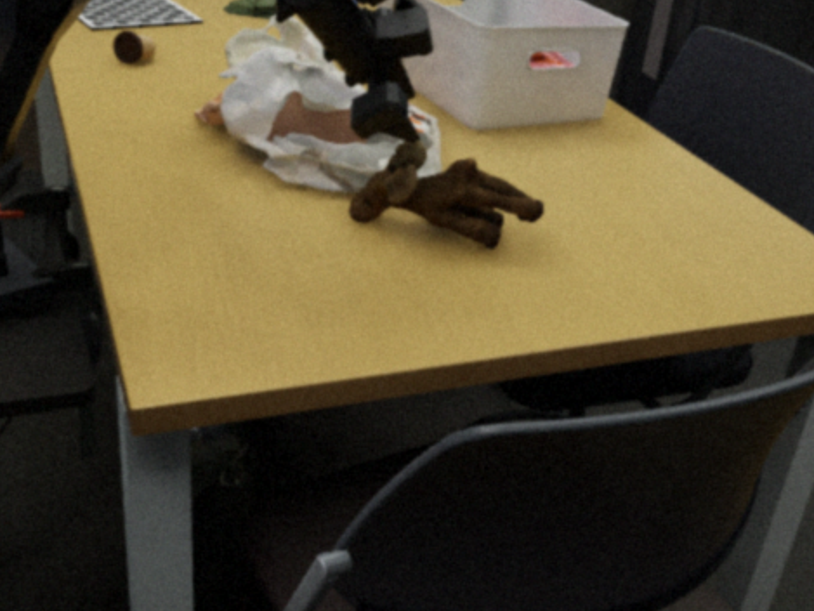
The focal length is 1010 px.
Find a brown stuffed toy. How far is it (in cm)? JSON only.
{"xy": [431, 203], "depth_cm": 119.9}
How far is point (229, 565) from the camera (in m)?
1.95
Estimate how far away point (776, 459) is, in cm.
141.2
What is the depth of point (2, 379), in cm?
112.9
